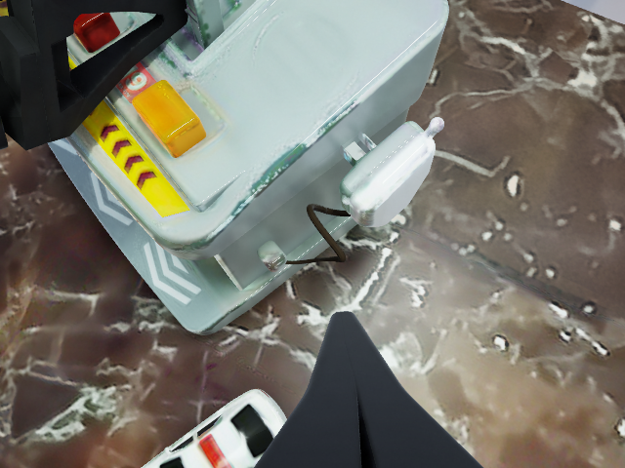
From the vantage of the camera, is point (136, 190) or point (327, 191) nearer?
point (136, 190)

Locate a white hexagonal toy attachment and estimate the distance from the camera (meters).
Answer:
(397, 156), 0.208 meters

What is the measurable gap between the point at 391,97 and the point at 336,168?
5.1cm

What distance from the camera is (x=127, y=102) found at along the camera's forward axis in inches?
8.45

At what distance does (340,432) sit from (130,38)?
195 mm

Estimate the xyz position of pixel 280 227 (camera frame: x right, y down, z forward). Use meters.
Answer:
(-0.017, -0.003, 0.268)

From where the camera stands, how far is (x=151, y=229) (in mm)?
208

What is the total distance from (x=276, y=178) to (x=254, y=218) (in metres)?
0.027

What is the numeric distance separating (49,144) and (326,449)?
1.210 ft

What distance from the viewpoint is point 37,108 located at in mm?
178

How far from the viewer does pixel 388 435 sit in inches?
2.54

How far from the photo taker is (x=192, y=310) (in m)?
0.312

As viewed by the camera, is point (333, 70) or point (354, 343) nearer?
point (354, 343)

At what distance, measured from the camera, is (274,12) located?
21.1 centimetres

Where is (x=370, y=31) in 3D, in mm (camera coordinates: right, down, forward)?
(24, -83, 202)

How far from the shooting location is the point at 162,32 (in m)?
0.212

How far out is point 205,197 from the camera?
0.652 feet
